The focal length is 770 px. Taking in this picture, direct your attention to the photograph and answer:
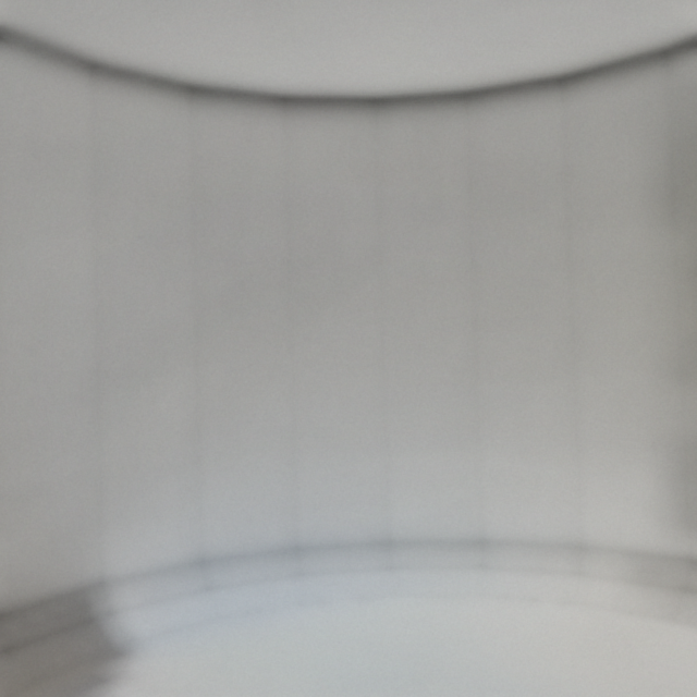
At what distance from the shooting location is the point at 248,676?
104mm

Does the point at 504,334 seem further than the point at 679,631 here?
Yes

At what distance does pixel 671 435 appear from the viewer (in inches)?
4.72

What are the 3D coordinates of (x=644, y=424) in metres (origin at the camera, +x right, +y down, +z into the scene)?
(0.047, 0.012, 0.122)

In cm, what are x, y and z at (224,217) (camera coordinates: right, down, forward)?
(-2.1, -2.2, 13.0)

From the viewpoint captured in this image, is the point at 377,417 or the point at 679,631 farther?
the point at 377,417

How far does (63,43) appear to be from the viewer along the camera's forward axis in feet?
0.358

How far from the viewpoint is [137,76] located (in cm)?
12.1

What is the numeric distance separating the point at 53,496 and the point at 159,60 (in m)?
0.067

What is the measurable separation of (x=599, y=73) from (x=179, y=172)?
0.071m

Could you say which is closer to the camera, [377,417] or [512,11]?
[512,11]

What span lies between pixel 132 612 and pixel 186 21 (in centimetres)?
8.6

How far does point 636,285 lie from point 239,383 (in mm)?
67

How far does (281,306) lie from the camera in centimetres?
13.4

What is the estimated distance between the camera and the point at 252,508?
131 mm

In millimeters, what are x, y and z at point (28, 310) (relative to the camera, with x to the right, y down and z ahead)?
(-45, -5, 107)

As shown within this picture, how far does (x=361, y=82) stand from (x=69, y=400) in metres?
0.070

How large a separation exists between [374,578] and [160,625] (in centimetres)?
3.7

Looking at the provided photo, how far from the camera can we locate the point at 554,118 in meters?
0.129

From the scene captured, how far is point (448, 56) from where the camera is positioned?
11.9 centimetres

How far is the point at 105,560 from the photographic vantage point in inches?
4.61
